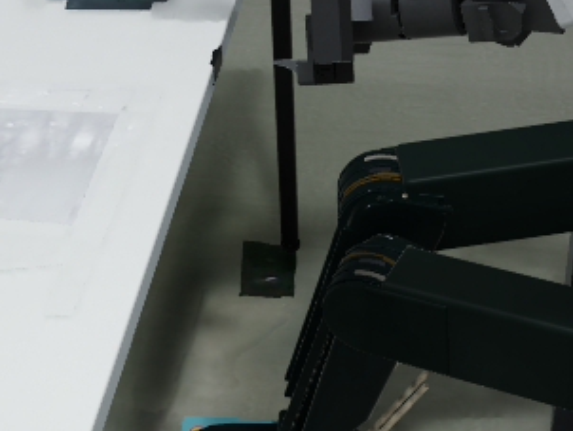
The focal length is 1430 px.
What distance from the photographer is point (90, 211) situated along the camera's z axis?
136.0cm

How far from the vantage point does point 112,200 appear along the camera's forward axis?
4.502 feet

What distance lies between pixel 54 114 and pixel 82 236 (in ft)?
0.676

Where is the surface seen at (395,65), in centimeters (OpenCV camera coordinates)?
(22.1, -30.4, 290.7)

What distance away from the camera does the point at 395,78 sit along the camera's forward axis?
2869 mm

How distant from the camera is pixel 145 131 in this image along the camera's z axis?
4.786 feet

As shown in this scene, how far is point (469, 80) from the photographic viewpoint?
2.855 metres

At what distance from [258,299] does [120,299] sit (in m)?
1.112

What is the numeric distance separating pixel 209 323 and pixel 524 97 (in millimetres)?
860

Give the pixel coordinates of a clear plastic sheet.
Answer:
[50, 164]

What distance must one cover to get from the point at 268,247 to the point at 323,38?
1311mm

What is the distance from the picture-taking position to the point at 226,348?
89.77 inches

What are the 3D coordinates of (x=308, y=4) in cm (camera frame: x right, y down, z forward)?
(4.7, -45.5, 310.4)

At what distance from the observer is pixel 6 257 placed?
4.302ft

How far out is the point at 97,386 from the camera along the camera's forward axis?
46.48 inches
